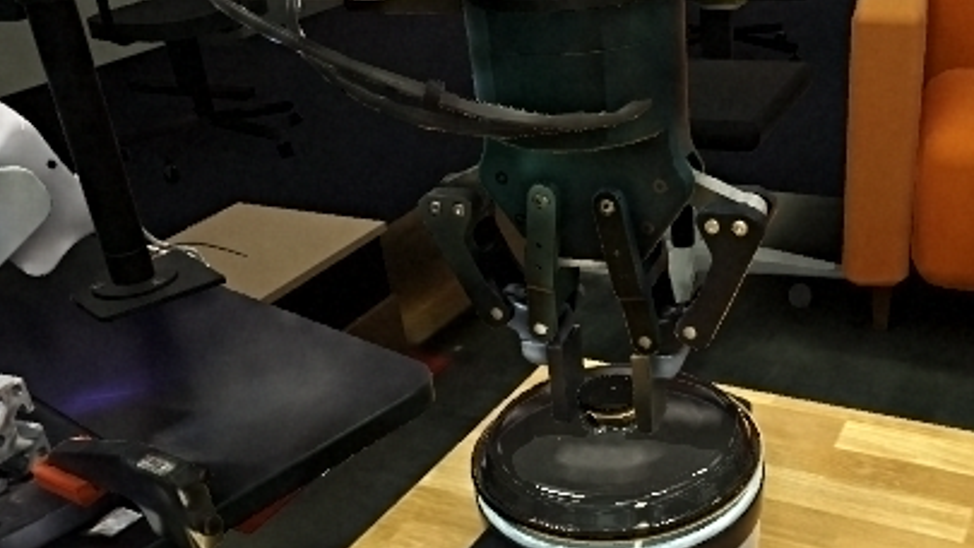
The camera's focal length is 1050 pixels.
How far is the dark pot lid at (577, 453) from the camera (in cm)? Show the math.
True size ≈ 12.5 cm
Edge pixels: (471, 453), (764, 453)
Apparent size = 764 − 471 = 293 px
Distance from the camera = focal length × true size ÷ apparent size = 1050 × 12.5 ÷ 293 = 44.8 cm
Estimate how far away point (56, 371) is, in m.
0.615
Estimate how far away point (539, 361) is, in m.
0.429
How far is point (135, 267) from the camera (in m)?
0.692
